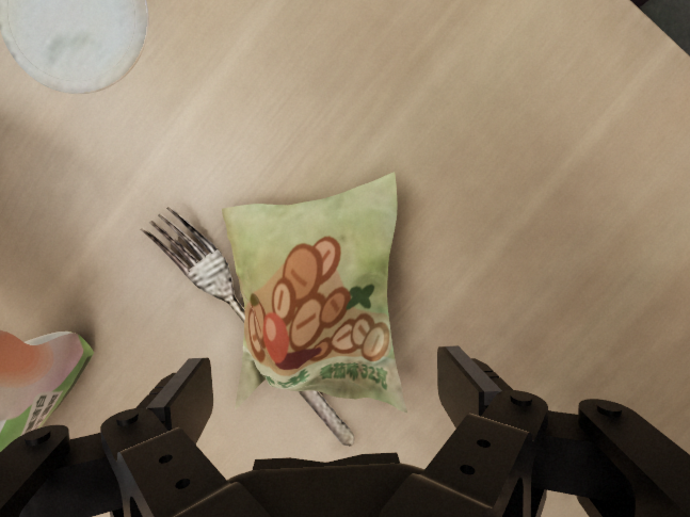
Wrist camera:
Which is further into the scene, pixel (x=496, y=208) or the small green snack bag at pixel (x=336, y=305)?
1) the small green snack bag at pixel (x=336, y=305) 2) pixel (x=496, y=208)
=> 2
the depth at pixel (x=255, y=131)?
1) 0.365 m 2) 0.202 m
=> 2
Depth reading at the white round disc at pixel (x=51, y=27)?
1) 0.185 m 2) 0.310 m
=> 1
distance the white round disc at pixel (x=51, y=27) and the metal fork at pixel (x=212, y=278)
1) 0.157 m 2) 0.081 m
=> 1
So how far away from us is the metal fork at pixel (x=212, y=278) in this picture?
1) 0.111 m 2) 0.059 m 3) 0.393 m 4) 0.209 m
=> 4
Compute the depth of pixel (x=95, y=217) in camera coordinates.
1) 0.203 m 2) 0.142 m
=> 1
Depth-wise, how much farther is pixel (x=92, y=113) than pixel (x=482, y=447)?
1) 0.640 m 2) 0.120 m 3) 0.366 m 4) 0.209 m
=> 2
